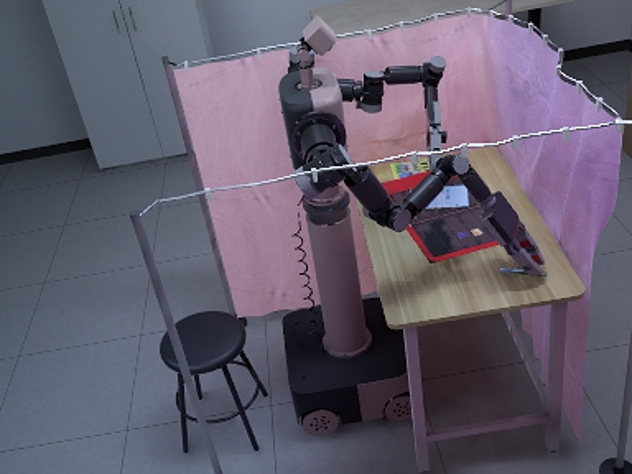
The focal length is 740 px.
For this image, determine the depth of the stool at pixel (224, 336). Tell me briefly. 2.69 meters from the camera.
For this image, determine the depth of the yellow picture book at pixel (402, 168). Tell me briefly. 2.96 meters from the camera.
For this image, determine the depth of the point at (208, 329). Tell me briefly. 2.73 meters from the camera.
For this image, determine the depth of the point at (112, 390). Tell me briefly. 3.21 meters from the camera.
